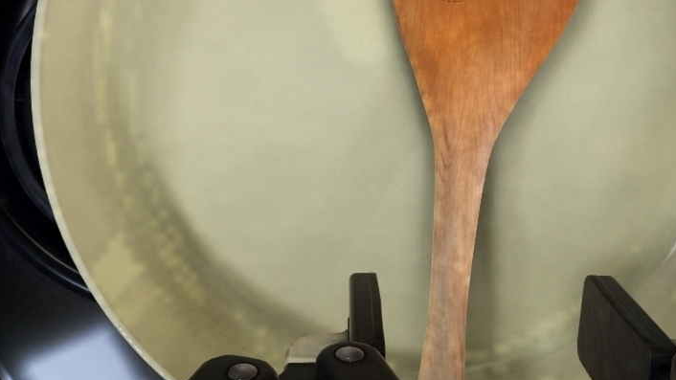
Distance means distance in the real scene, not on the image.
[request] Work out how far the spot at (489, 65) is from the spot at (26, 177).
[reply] 199 mm
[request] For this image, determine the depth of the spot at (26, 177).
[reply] 296 mm
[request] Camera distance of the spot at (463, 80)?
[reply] 275 mm
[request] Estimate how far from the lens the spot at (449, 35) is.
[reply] 275 mm
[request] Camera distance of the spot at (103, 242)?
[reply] 270 mm
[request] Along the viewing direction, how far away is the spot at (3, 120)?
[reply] 290 mm
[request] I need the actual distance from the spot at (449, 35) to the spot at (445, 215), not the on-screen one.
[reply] 71 mm
